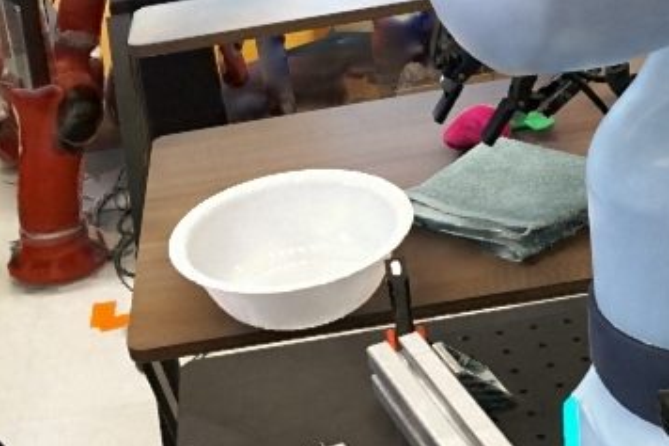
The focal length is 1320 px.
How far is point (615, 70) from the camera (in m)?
0.91
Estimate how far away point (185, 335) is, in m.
1.13
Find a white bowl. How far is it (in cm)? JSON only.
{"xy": [292, 258], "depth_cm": 120.4}
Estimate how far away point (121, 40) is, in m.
1.53
